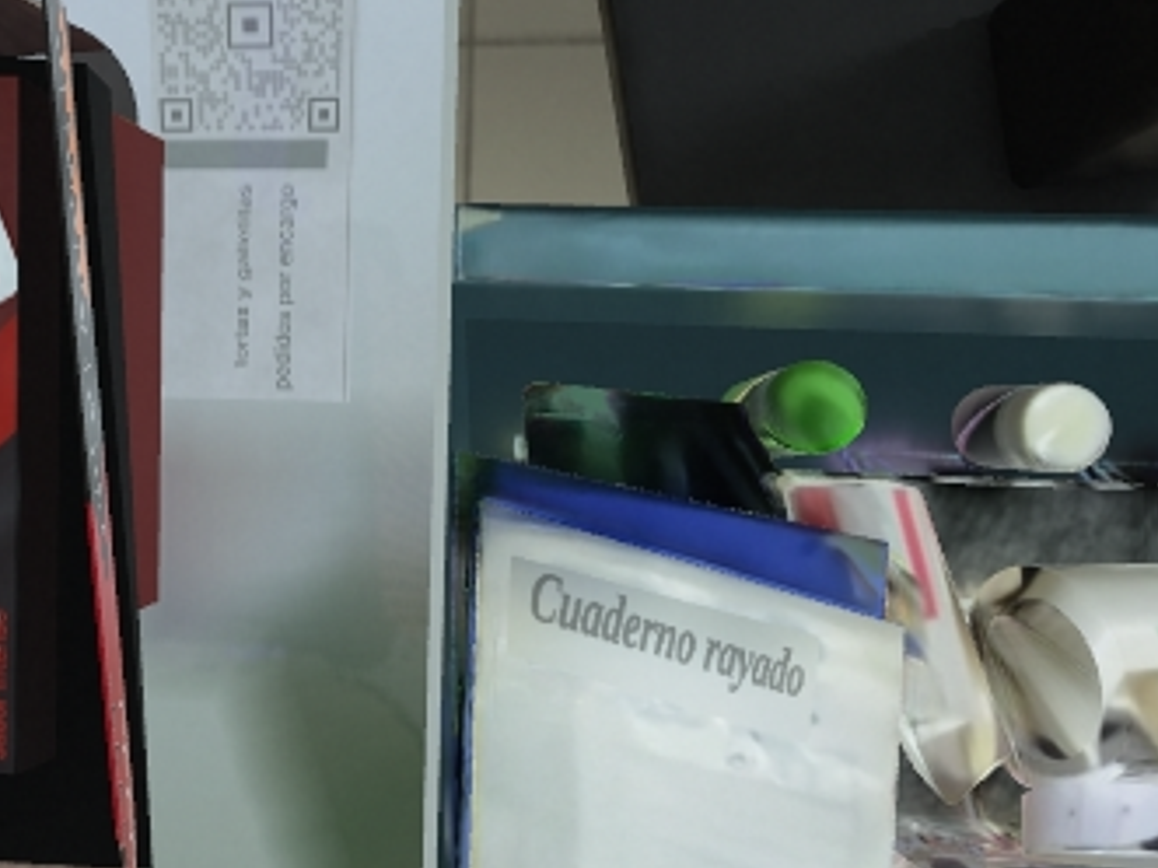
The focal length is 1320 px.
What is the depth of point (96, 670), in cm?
19.6
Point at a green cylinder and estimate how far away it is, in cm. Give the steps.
Location: (795, 418)
Opposite edges: (752, 427), (860, 392)
Size in pixels = sqrt((860 - 752)**2 + (427 - 392)**2) = 114 px
Actual size ~ 2.7 cm
Distance from the camera = focal length * actual size / size in pixels = 1320 * 2.7 / 114 = 31.3 cm
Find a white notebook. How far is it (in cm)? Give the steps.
Location: (760, 649)
Opposite edges: (452, 740), (899, 740)
Size in pixels = 899 - 452 = 447 px
Actual size ~ 10.3 cm
Distance from the camera = focal length * actual size / size in pixels = 1320 * 10.3 / 447 = 30.4 cm
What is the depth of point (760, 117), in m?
1.09
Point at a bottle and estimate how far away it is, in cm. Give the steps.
Location: (1030, 414)
Opposite edges: (1032, 385), (1032, 469)
Size in pixels = 469 - 385 = 84 px
Actual size ~ 2.0 cm
Distance from the camera = focal length * actual size / size in pixels = 1320 * 2.0 / 84 = 31.4 cm
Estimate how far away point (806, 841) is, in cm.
30.2
